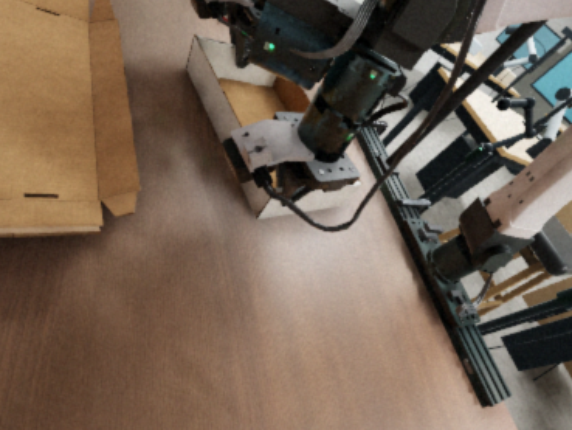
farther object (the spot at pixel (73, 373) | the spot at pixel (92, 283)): spot at pixel (92, 283)
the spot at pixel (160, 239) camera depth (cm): 33.5
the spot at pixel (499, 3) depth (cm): 20.2
